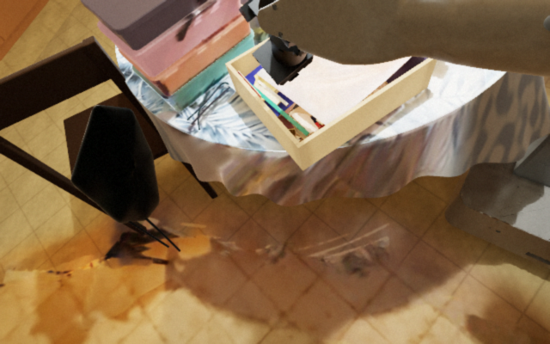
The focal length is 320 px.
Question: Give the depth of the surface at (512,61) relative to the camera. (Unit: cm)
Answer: 22.9

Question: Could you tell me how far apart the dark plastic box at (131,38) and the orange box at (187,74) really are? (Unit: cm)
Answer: 14.8

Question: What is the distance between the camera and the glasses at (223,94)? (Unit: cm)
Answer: 79.2

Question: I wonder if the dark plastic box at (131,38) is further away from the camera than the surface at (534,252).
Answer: no

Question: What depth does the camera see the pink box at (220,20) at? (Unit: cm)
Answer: 70.6

